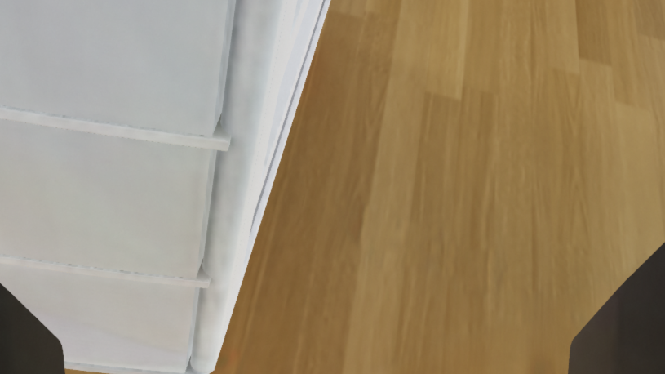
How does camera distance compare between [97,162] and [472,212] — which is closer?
[97,162]

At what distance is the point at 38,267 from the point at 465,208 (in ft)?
0.982

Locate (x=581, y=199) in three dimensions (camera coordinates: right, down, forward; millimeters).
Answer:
(167, 8, 532)

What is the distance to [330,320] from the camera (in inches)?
17.37

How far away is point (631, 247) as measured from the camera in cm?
51.6

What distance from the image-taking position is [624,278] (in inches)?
19.65

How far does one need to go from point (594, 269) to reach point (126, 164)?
14.02 inches

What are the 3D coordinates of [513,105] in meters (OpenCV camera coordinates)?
(0.132, -0.059, 0.575)

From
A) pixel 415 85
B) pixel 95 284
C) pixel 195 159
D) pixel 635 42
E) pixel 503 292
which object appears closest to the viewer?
pixel 195 159

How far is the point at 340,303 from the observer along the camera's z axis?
44.9 cm

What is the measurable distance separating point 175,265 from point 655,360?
0.719ft

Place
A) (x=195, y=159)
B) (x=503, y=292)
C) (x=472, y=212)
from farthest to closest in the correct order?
1. (x=472, y=212)
2. (x=503, y=292)
3. (x=195, y=159)

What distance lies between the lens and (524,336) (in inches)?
18.09

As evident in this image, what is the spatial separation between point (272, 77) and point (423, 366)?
10.27 inches

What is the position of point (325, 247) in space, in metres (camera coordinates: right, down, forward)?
(-0.004, 0.036, 0.469)

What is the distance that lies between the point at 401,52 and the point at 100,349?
0.340m

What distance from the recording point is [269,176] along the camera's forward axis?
40.3 centimetres

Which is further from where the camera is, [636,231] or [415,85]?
[415,85]

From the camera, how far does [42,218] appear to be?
252 mm

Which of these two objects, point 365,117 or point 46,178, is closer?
point 46,178

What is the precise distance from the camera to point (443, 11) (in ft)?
2.047

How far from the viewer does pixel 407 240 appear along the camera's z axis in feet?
1.588

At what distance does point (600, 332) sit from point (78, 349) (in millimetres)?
284
